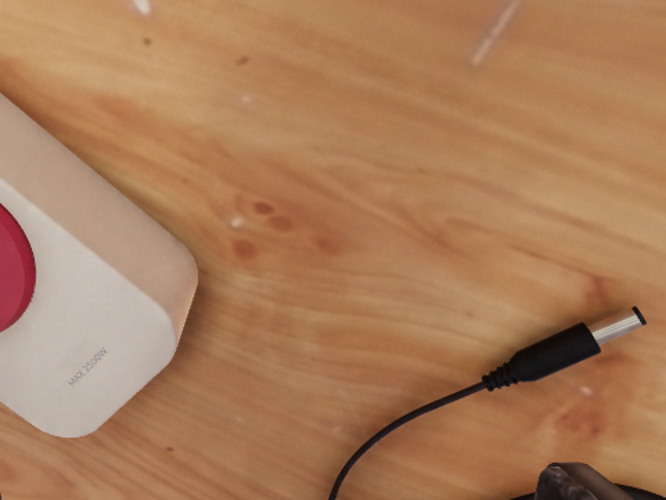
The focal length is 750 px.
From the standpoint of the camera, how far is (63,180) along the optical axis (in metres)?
0.148

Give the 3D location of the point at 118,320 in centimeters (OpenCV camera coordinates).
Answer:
(-4.4, 1.4, 14.6)

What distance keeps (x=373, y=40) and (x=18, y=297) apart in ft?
0.286

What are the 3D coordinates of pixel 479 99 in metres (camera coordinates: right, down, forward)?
(0.028, -0.030, 0.159)

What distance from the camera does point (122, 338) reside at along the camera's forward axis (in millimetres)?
148

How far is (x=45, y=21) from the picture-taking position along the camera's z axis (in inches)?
5.82

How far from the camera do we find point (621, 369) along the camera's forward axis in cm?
18.9

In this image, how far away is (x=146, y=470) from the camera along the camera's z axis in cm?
20.3

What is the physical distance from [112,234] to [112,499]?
0.097 m

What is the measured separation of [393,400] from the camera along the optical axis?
19.3 centimetres

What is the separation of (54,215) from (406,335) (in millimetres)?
88

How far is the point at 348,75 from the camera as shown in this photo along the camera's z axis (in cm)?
15.6

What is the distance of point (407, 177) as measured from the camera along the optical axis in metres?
0.166

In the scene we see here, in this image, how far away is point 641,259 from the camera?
0.176 metres

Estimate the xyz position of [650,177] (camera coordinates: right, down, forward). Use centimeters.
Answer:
(6.3, -1.5, 16.8)
